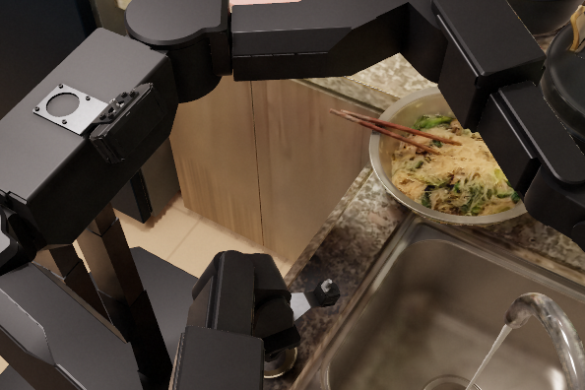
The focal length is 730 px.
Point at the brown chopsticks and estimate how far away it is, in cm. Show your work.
Position in the image: (372, 120)
Opposite edges: (340, 111), (458, 143)
Apparent size = sqrt((458 - 340)^2 + (143 - 111)^2) = 122 px
Physical size: about 20.3 cm
Depth = focal length * physical size / apparent size = 730 * 20.3 / 122 = 121.5 cm
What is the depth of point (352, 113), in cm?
116.8
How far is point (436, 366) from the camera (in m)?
1.253
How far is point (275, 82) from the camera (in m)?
1.517
